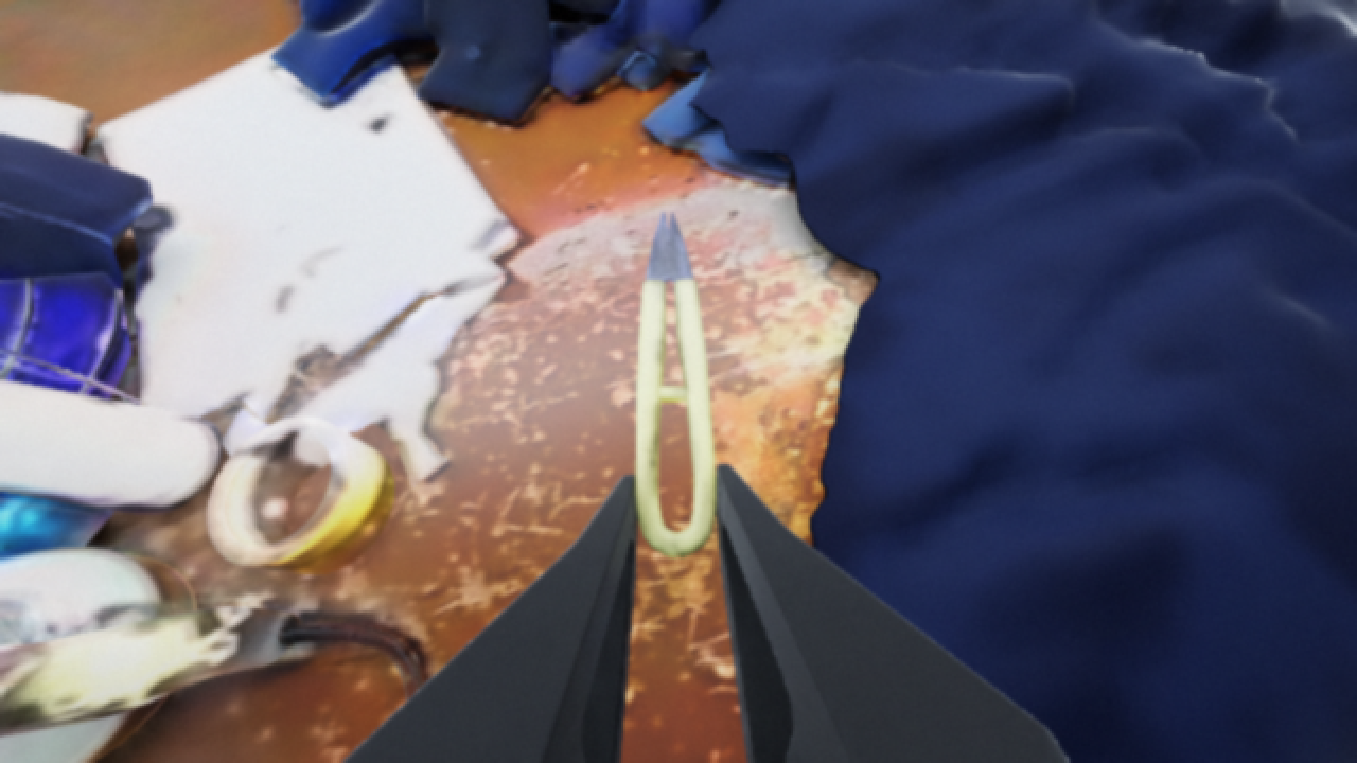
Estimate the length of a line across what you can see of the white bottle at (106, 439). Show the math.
Real size ≈ 5.9 cm
Opposite edges: (94, 506), (114, 400)
Size in the image = √((114 − 94)² + (506 − 400)²) = 108 px
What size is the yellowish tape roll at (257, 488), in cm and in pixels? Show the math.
Real size ≈ 9.0 cm
Opposite edges: (225, 464), (376, 540)
Size in the image = √((376 − 225)² + (540 − 464)²) = 169 px
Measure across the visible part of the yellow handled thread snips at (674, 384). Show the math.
Real size ≈ 2.0 cm
Opposite edges: (636, 384), (710, 384)
Size in the image = 710 − 636 = 74 px
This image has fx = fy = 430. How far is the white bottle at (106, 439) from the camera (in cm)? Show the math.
Depth = focal length × real size / size in the image = 430 × 5.9 / 108 = 23.5 cm
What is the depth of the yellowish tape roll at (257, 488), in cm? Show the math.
Depth = focal length × real size / size in the image = 430 × 9.0 / 169 = 22.9 cm
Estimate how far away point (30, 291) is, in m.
0.265
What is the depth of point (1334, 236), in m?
0.194
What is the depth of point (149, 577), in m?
0.224
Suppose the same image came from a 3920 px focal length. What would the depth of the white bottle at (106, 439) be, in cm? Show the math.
Depth = focal length × real size / size in the image = 3920 × 5.9 / 108 = 214.1 cm
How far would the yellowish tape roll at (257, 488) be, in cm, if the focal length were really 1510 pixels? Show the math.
Depth = focal length × real size / size in the image = 1510 × 9.0 / 169 = 80.4 cm
